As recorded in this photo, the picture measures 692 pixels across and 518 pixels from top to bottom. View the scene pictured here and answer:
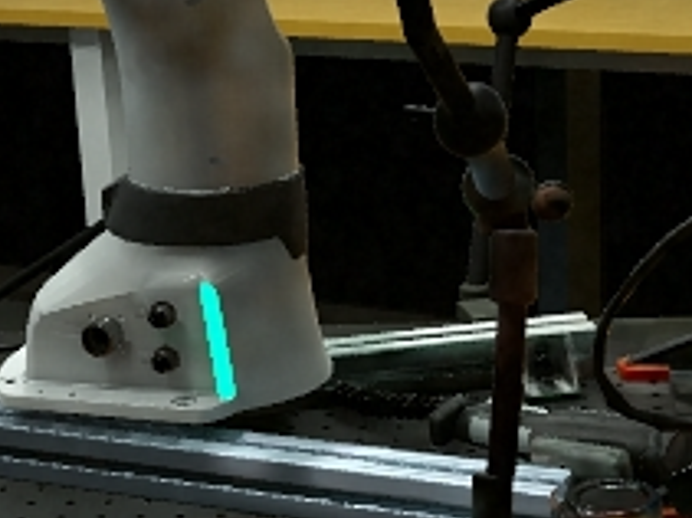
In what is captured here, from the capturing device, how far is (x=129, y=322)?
50.89 inches

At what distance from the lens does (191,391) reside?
1.292 metres

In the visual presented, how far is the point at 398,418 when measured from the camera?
137.5cm

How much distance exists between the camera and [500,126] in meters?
0.898

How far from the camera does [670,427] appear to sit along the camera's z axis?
2.621 feet

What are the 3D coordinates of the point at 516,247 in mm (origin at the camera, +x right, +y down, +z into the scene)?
(87, -6, 1037)

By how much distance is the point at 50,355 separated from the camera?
51.85 inches

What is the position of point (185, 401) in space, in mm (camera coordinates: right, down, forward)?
(-103, 91, 1287)

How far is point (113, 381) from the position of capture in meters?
1.308

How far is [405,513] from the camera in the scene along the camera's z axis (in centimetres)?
120.1

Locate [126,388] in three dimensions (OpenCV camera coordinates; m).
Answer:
(-0.142, 0.084, 1.306)

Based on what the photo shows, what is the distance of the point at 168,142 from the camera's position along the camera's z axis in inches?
49.75
